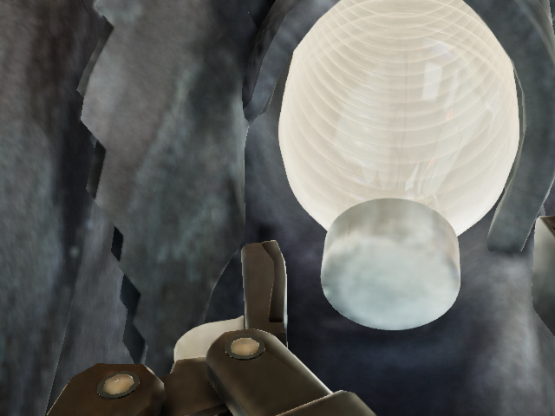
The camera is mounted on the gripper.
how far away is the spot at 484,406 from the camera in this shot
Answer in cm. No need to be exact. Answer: 16 centimetres
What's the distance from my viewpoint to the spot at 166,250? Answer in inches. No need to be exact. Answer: 6 inches
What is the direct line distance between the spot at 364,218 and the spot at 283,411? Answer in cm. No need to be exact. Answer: 7 centimetres
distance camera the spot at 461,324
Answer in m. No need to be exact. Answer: 0.18 metres
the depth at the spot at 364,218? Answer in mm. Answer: 170 millimetres
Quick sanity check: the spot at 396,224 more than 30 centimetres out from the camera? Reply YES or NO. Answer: NO
